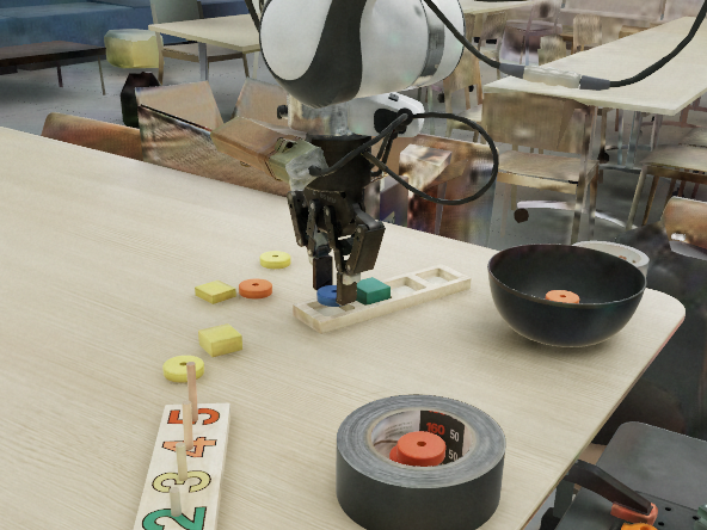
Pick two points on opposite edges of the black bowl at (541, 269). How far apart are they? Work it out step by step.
Physical size: about 15.4 cm
Opposite edges: (489, 286), (638, 305)
Size in the image = sqrt((638 - 489)^2 + (305 - 286)^2) = 150 px
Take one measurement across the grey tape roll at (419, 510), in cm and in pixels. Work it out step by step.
Physical size: about 12.1 cm
Opposite edges: (335, 461), (502, 475)
Size in the image = sqrt((502 - 335)^2 + (475 - 461)^2) = 168 px
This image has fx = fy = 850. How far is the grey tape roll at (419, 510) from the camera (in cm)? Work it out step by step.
Depth = focal length * physical size / size in the image = 850 * 12.1 / 168 = 61.2 cm
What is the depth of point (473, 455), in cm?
62.1
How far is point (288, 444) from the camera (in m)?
0.701
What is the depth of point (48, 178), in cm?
128.7
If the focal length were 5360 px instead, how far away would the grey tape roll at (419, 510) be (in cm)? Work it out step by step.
Depth = focal length * physical size / size in the image = 5360 * 12.1 / 168 = 386.0 cm
